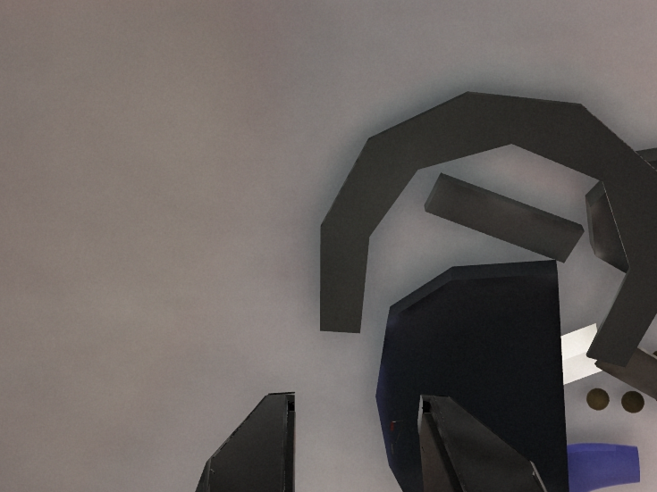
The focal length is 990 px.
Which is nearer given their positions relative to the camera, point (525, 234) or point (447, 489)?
point (447, 489)

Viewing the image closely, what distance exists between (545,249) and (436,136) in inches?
1.04

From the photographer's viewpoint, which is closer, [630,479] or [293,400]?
[293,400]

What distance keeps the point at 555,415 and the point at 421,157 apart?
4.7 centimetres

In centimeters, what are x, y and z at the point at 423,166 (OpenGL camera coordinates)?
(1.3, 1.1, -13.6)

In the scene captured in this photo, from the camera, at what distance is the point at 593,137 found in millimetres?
134

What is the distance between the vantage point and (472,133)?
134mm

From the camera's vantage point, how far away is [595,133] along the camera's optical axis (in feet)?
0.439

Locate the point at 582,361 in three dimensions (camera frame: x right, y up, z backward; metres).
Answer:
(0.039, -0.018, -0.156)

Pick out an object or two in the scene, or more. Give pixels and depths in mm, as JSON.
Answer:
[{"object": "dark grey bar", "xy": [544, 237], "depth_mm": 146}]

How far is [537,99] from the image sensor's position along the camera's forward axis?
13.2cm

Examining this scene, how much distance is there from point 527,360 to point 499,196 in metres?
0.026

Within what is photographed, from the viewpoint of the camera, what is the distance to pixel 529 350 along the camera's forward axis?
0.490 ft

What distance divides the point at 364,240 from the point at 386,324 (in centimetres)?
1.6

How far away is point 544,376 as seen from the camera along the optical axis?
0.151m

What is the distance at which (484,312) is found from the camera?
5.82 inches

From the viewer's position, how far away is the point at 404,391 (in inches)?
6.12
